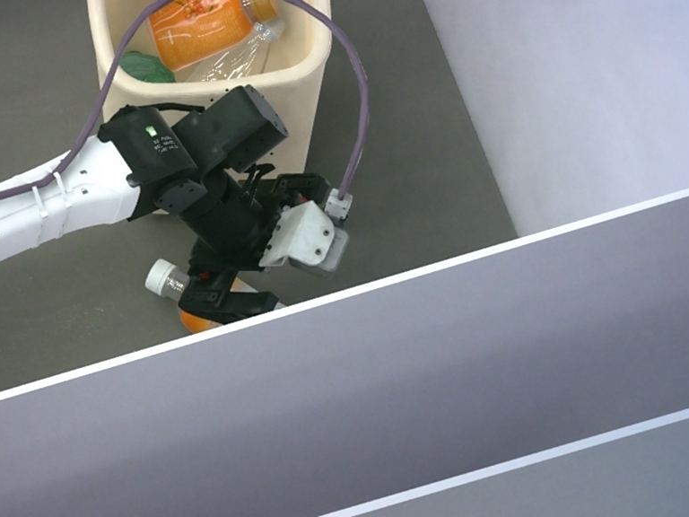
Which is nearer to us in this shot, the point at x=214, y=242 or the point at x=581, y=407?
The point at x=581, y=407.
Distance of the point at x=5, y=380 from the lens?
3.14 meters.
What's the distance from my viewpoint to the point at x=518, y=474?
2.14 meters.
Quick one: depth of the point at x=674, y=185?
2.71 meters.
